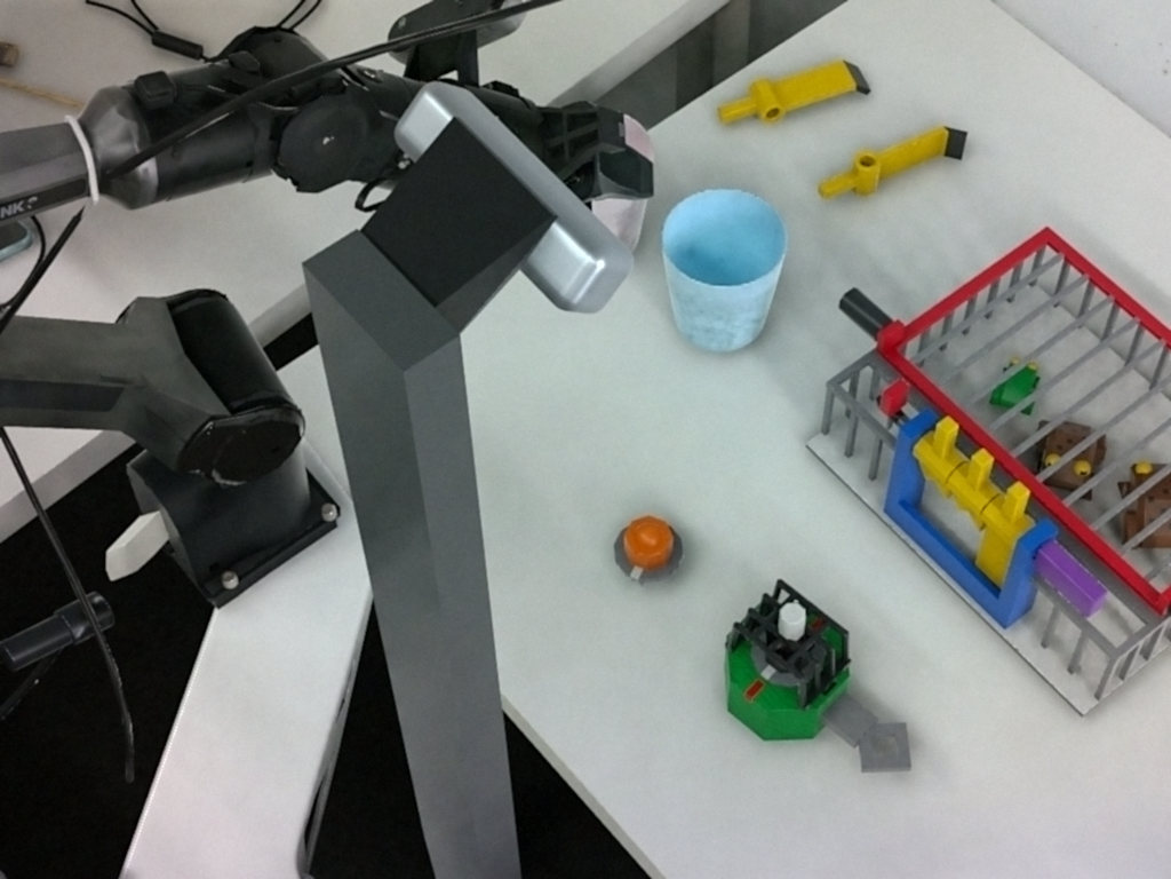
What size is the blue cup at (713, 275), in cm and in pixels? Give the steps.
Real size: about 10.0 cm
Opposite edges: (695, 345), (737, 190)
Size in the image = sqrt((737 - 695)^2 + (345 - 190)^2) = 161 px
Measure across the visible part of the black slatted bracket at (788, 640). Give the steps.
Real size: about 6.3 cm
Opposite edges: (748, 608), (835, 679)
Size in the image = sqrt((835 - 748)^2 + (679 - 608)^2) = 112 px
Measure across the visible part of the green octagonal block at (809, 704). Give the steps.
Real size: about 10.5 cm
Opposite edges: (725, 678), (907, 736)
Size in the image = sqrt((907 - 725)^2 + (736 - 678)^2) = 191 px
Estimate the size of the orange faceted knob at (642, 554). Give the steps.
Real size: about 4.1 cm
Opposite edges: (622, 571), (674, 529)
Size in the image = sqrt((674 - 622)^2 + (571 - 529)^2) = 67 px
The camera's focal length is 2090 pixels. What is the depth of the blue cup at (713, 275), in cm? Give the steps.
Depth = focal length * real size / size in the image = 2090 * 10.0 / 161 = 129.8 cm
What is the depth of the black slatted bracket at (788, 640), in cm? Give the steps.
Depth = focal length * real size / size in the image = 2090 * 6.3 / 112 = 117.6 cm
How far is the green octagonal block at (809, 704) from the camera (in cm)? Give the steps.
Depth = focal length * real size / size in the image = 2090 * 10.5 / 191 = 114.9 cm
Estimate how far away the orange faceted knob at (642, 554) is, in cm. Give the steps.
Depth = focal length * real size / size in the image = 2090 * 4.1 / 67 = 127.9 cm
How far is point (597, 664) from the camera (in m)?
1.196
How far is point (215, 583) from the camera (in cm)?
119.9
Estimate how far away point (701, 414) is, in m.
1.287
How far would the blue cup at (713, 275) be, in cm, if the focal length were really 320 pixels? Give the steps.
Depth = focal length * real size / size in the image = 320 * 10.0 / 161 = 19.9 cm
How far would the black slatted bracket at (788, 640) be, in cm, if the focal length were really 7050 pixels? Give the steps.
Depth = focal length * real size / size in the image = 7050 * 6.3 / 112 = 396.6 cm
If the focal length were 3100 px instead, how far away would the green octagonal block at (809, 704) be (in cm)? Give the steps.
Depth = focal length * real size / size in the image = 3100 * 10.5 / 191 = 170.4 cm
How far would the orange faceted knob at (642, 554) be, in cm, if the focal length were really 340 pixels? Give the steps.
Depth = focal length * real size / size in the image = 340 * 4.1 / 67 = 20.8 cm
